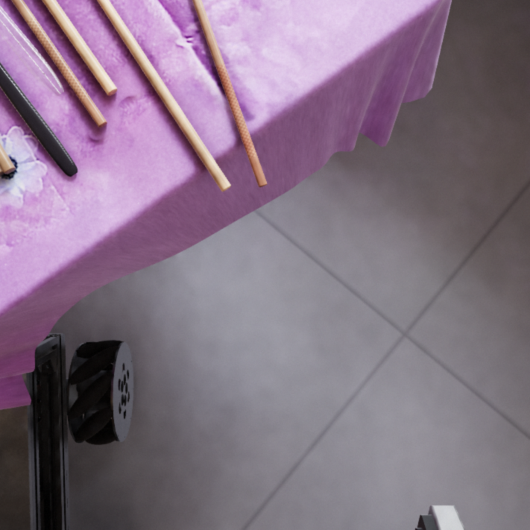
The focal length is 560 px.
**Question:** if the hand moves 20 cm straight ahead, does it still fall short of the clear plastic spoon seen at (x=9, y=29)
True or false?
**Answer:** true

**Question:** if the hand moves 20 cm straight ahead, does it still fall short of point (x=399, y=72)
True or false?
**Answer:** true

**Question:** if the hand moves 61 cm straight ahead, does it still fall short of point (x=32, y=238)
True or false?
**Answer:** false

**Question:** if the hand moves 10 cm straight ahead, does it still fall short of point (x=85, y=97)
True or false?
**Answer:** true

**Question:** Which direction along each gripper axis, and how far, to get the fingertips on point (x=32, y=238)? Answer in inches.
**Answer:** left by 5.1; down by 3.1; forward by 10.2

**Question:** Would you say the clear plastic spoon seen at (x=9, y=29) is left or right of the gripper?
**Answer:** left

